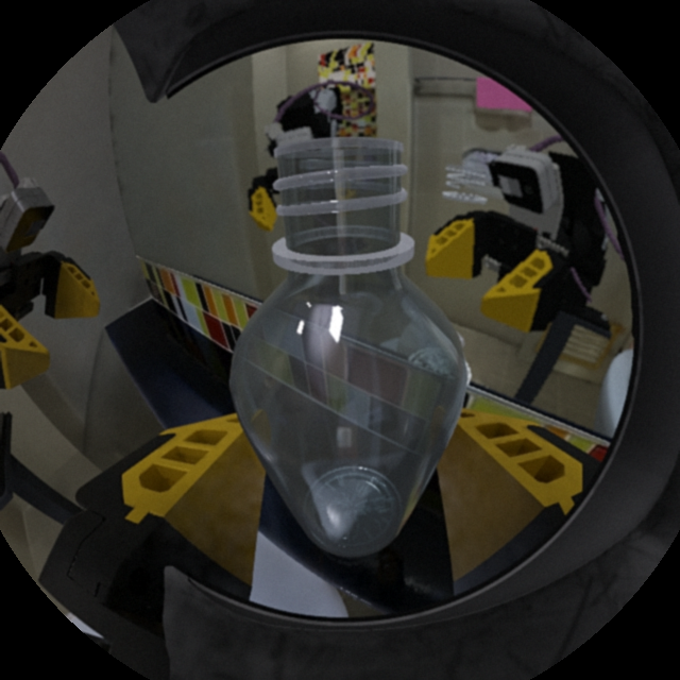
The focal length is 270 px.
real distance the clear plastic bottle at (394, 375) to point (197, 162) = 24.0 cm
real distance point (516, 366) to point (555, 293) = 4.3 cm
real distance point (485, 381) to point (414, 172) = 11.1 cm
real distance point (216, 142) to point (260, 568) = 44.6 cm
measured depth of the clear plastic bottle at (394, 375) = 4.6 cm
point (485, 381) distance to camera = 13.1 cm
